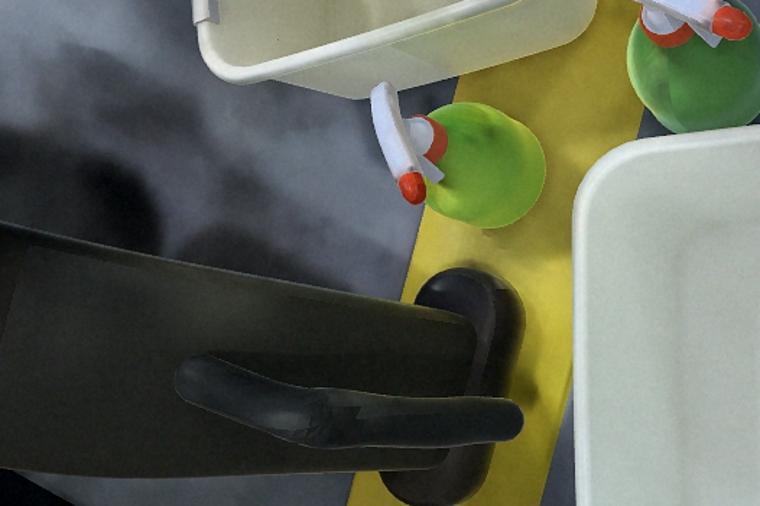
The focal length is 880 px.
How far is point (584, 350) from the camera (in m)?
0.469
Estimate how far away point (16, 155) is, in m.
0.941
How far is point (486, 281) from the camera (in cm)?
62.5
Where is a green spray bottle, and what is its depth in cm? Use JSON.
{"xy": [513, 177], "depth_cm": 59.4}
